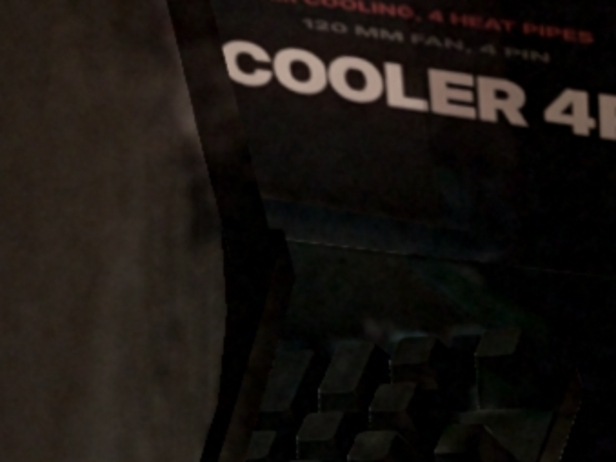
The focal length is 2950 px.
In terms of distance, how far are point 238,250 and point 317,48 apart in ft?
0.273

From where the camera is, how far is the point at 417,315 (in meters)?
0.825

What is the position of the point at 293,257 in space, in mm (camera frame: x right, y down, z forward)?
(-4, 7, 824)

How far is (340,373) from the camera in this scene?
0.810 m

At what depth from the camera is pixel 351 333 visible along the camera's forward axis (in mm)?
838

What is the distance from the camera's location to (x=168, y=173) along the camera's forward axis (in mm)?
612

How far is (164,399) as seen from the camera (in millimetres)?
602

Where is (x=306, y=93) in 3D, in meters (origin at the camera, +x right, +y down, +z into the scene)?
(-0.001, -0.037, 0.803)

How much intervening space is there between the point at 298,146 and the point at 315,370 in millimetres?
63

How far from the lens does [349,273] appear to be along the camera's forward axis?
0.822m

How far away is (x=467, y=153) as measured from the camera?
2.611ft

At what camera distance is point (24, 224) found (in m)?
0.517

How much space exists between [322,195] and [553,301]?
0.072 metres

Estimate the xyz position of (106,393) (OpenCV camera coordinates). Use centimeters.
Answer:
(-3.8, 3.1, 55.5)

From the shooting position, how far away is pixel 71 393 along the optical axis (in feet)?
1.751
